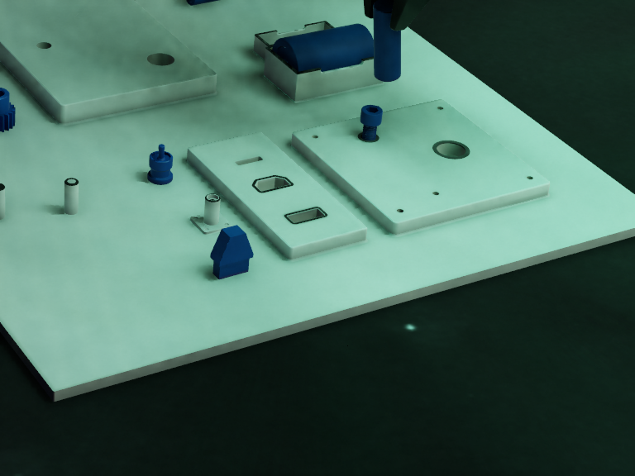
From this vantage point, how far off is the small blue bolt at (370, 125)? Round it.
About 106 centimeters.
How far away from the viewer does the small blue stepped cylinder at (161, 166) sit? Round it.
About 101 centimeters.
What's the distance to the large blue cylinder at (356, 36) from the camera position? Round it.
About 113 centimeters.
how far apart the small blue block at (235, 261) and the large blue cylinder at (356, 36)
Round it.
About 24 centimeters.
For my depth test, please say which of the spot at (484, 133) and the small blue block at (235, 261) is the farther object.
The spot at (484, 133).
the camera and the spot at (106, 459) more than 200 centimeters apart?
No.
